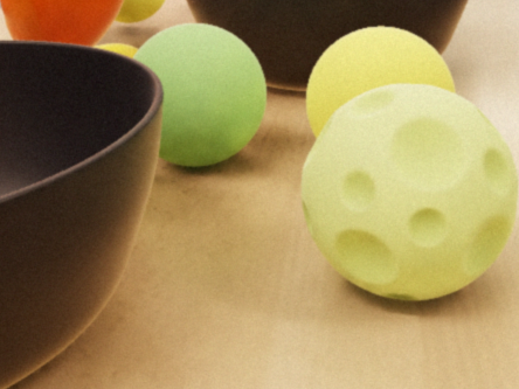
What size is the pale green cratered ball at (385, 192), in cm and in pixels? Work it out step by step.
True size: about 6.1 cm
Edge pixels: (301, 192), (517, 192)
Apparent size = 517 - 301 = 216 px
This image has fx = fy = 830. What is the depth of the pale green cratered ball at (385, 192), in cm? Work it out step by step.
Distance = focal length * true size / apparent size = 830 * 6.1 / 216 = 23.4 cm
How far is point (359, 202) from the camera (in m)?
0.228
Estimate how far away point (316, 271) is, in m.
0.269
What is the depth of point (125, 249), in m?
0.227
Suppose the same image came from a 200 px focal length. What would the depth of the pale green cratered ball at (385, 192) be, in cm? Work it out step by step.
Distance = focal length * true size / apparent size = 200 * 6.1 / 216 = 5.6 cm
